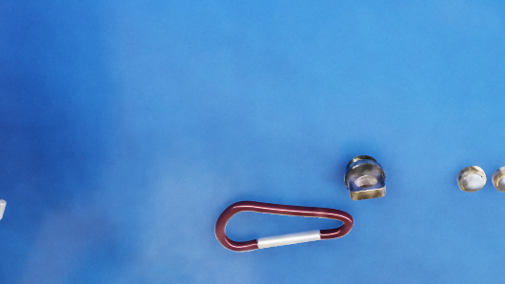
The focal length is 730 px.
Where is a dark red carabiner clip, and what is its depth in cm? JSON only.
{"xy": [312, 211], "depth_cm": 23.5}
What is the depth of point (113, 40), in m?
0.201
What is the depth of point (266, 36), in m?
0.201
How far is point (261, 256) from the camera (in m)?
0.251
